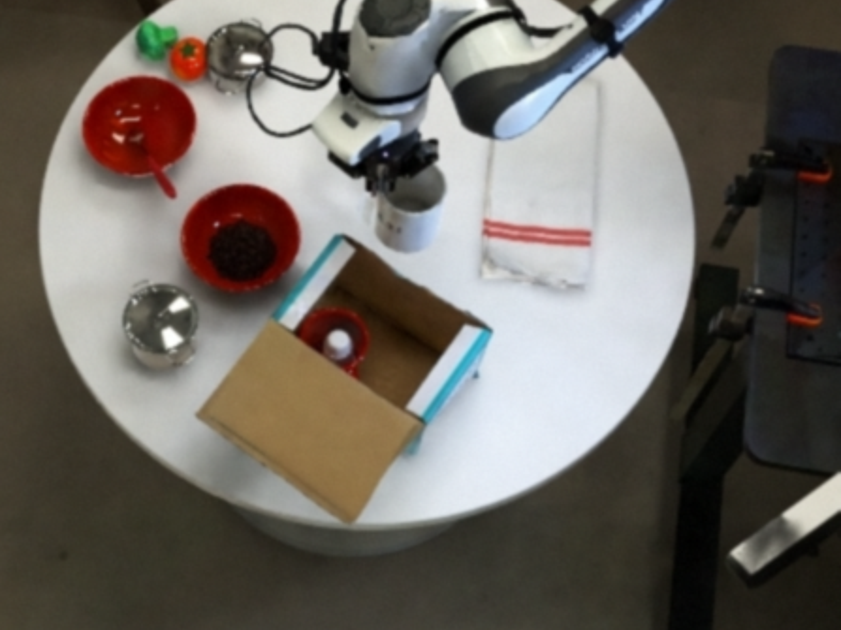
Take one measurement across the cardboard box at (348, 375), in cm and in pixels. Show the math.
Actual size ≈ 23.8 cm
Edge pixels: (271, 315), (423, 434)
Size in the image = √((423 - 271)² + (434 - 315)²) = 193 px
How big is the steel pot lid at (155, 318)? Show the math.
Actual size ≈ 10.1 cm
Edge pixels: (122, 318), (199, 318)
Size in the image = 199 - 122 = 77 px
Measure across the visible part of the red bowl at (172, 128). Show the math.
Actual size ≈ 16.1 cm
Edge pixels: (100, 163), (177, 86)
Size in the image = √((177 - 100)² + (163 - 86)²) = 109 px
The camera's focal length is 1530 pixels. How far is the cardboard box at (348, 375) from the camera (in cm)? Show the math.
Depth = focal length · actual size / size in the image = 1530 · 23.8 / 193 = 188.7 cm
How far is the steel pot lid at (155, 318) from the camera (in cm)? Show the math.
Depth = focal length · actual size / size in the image = 1530 · 10.1 / 77 = 200.7 cm
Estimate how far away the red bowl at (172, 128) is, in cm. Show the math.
Depth = focal length · actual size / size in the image = 1530 · 16.1 / 109 = 226.0 cm
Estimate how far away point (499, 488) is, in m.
1.958
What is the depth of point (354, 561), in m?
2.671
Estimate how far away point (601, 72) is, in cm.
221.0
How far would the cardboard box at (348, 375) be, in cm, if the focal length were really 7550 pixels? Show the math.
Depth = focal length · actual size / size in the image = 7550 · 23.8 / 193 = 931.0 cm
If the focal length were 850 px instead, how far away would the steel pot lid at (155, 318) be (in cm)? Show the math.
Depth = focal length · actual size / size in the image = 850 · 10.1 / 77 = 111.5 cm
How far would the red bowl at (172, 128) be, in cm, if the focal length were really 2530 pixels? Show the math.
Depth = focal length · actual size / size in the image = 2530 · 16.1 / 109 = 373.7 cm
